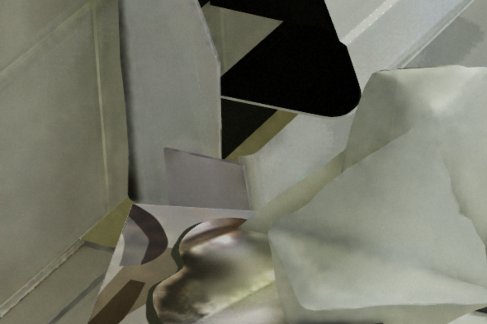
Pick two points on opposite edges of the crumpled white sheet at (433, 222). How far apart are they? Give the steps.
True span ≈ 9.8 cm
Endpoints: (374, 72), (468, 312)
Span in pixels = √((468 - 374)² + (312 - 72)²) = 258 px
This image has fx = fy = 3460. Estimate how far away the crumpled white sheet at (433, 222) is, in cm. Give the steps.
Distance from the camera = focal length × true span / span in pixels = 3460 × 9.8 / 258 = 131.4 cm
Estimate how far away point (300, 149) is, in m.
1.570
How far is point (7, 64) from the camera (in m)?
1.511
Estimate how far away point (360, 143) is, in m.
1.309
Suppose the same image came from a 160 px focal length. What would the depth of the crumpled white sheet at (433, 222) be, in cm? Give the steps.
Distance from the camera = focal length × true span / span in pixels = 160 × 9.8 / 258 = 6.1 cm
